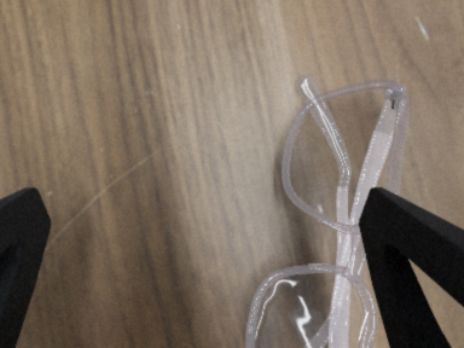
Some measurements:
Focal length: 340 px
Lining my fingers up with pixel [138, 302] takes a sideways move of 0.032 metres to the left.
The lateral shift required before the jaws line up with pixel [102, 317] is 0.048 metres to the left.
Pixel [458, 116] is positioned to the gripper's right.
The approach depth from the fingertips to pixel [458, 116] is about 0.069 metres.
